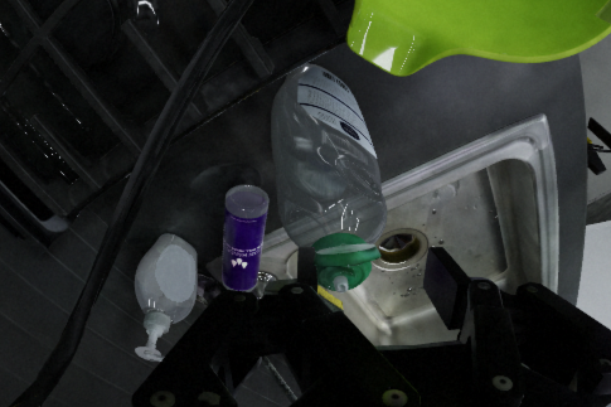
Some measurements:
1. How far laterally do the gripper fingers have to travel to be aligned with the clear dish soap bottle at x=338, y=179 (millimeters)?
left: 14
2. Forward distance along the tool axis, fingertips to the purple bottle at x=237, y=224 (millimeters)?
208
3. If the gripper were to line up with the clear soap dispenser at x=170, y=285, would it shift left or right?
left
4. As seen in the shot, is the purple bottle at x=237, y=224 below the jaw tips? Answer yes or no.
No.
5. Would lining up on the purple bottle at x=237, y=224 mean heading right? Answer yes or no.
No.
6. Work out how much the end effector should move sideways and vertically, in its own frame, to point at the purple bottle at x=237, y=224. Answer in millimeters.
left: 101 and down: 52
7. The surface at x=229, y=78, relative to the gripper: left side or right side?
left
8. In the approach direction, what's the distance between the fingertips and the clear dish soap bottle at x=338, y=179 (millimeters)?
24
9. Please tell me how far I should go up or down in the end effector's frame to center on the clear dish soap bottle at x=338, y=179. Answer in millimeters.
up: 36
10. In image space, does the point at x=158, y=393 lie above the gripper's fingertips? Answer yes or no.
No.
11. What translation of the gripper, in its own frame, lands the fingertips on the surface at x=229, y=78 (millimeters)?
left: 84, up: 93 and forward: 109
